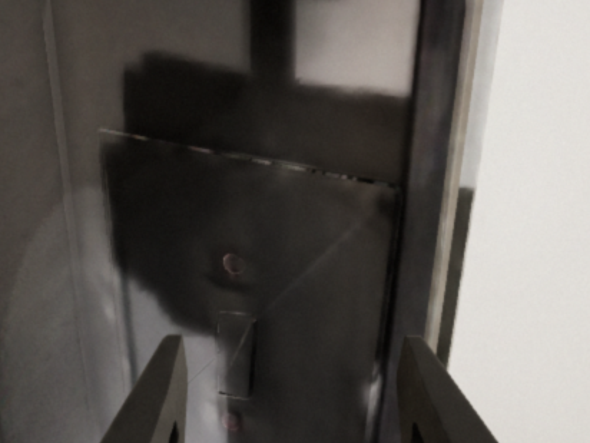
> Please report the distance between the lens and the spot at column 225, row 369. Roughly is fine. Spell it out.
twenty-seven centimetres
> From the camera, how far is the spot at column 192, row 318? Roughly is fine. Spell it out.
twenty-six centimetres
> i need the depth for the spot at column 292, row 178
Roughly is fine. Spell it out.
twenty-two centimetres
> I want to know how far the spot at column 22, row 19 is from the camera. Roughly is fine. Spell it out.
twenty-three centimetres
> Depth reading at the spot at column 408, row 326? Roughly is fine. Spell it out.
twenty-three centimetres
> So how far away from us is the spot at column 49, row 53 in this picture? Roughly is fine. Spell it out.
twenty-five centimetres
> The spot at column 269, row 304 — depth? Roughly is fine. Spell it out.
twenty-four centimetres
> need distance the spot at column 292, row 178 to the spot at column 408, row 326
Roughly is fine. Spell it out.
six centimetres
